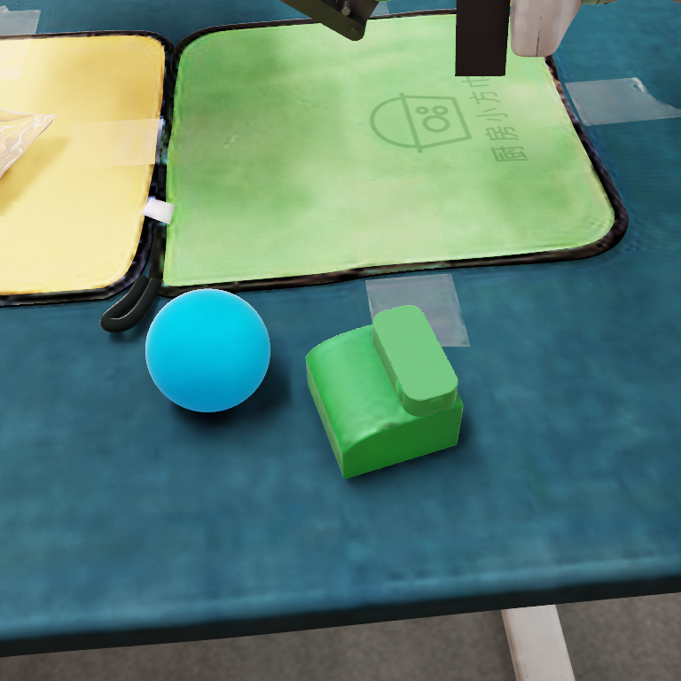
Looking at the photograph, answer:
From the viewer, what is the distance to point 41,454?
0.437m

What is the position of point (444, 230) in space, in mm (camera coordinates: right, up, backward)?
(66, 70, -533)

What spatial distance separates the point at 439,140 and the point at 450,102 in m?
0.046

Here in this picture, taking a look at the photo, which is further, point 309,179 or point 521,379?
point 309,179

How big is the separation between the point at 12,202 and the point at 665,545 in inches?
17.51

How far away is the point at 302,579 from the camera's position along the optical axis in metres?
0.392

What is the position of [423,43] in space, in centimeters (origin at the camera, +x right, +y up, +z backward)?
(6.6, 23.5, -66.6)

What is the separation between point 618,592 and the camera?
1.322 ft

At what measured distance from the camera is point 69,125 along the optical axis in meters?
0.608

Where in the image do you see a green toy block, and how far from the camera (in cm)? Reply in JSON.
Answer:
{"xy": [412, 390], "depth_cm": 39.5}

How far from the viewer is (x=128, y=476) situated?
0.428 metres

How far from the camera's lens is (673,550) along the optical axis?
0.398 m

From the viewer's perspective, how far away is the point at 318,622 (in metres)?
0.395

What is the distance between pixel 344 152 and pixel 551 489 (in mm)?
281

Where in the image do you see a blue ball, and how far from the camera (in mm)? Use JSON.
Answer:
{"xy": [203, 356], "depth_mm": 406}

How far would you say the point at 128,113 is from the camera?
615 mm

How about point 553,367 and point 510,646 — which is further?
point 510,646

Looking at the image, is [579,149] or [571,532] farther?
[579,149]

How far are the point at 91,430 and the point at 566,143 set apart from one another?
1.213 ft
